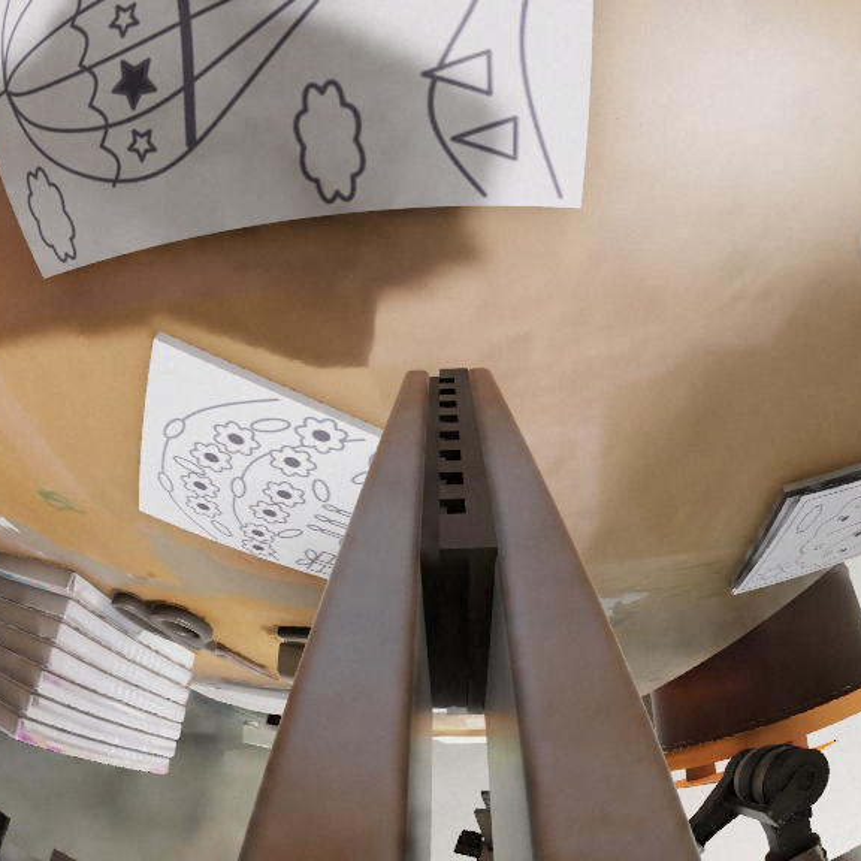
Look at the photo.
Operator: Along the gripper's pointing direction, would the grey handled scissors at (181, 628) lie beyond a 5 cm advance? Write 1 for yes and 0 for no.
Robot: 1
Operator: How far does the arm still need to advance before the fingertips are even with the surface at (56, 727)?
Robot: 0.8 cm
Operator: how far forward must the claw go to be level with the booklet pack at (142, 721)
Robot: 6.4 cm
Operator: Hey, is the surface at (531, 79) within 14 cm of your fingertips right now? Write 1 for yes and 0 for no.
Robot: 1
Operator: The booklet pack at (142, 721) — how much sideways and how much up or down to line up?
Robot: Left: 23.5 cm, then down: 28.7 cm
Operator: For the grey handled scissors at (181, 628), what's the left/right correction for the gripper?
Robot: Left: 18.5 cm
Operator: Give the up/down error between the gripper's forward axis and the grey handled scissors at (181, 628), measured in the wrist camera view.
Robot: Down: 21.4 cm
